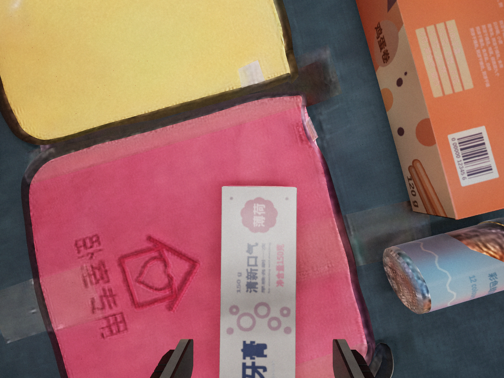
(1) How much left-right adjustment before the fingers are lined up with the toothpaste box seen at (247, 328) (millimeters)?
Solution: left 13 millimeters
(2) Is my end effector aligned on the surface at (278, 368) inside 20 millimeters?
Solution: no
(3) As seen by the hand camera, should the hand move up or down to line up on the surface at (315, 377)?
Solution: down
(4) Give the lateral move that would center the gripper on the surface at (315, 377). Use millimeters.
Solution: right 50 millimeters
